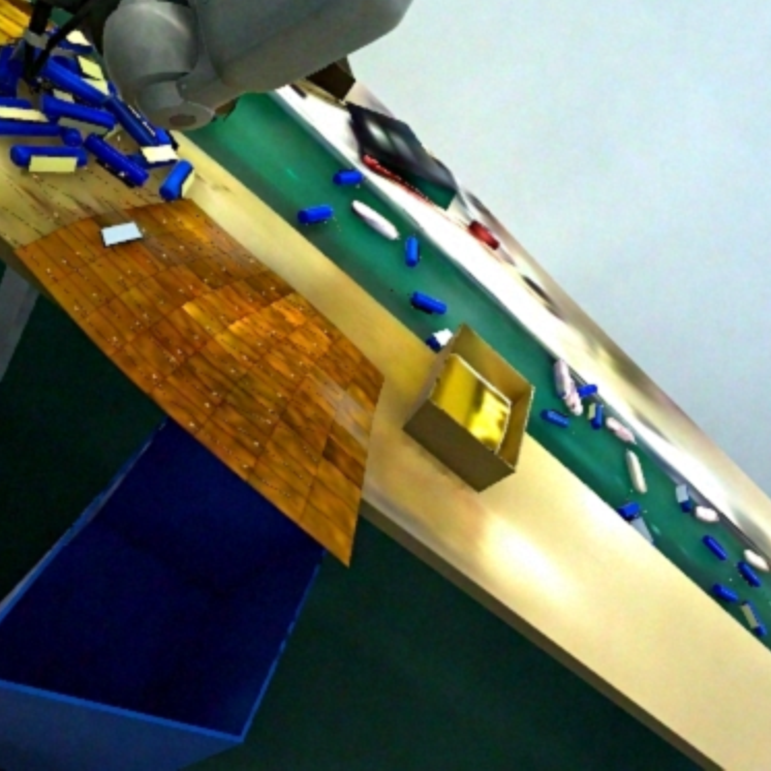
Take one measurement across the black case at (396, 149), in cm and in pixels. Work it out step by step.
True span ≈ 27.4 cm
Endpoints: (348, 101), (450, 203)
Span in the image = √((450 − 348)² + (203 − 101)²) = 144 px
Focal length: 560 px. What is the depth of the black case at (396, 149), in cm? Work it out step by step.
Depth = focal length × true span ÷ span in the image = 560 × 27.4 ÷ 144 = 106.6 cm
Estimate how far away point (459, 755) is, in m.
1.394
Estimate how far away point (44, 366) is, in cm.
120.9
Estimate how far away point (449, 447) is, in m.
0.721
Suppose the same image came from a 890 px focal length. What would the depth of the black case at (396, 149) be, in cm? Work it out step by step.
Depth = focal length × true span ÷ span in the image = 890 × 27.4 ÷ 144 = 169.3 cm
